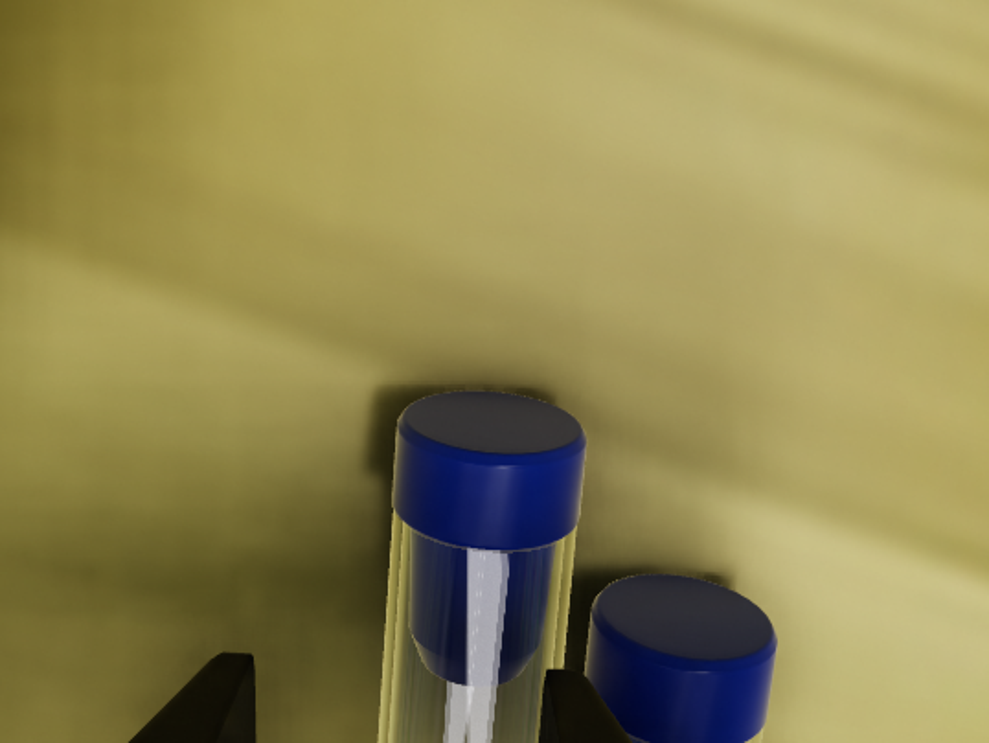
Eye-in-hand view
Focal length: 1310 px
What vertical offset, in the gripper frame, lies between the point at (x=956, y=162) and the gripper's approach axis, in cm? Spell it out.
up by four centimetres
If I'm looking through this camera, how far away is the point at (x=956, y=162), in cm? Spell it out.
eleven centimetres
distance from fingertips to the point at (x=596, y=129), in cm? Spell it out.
five centimetres
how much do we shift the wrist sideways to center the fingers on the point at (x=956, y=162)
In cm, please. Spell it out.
right by five centimetres
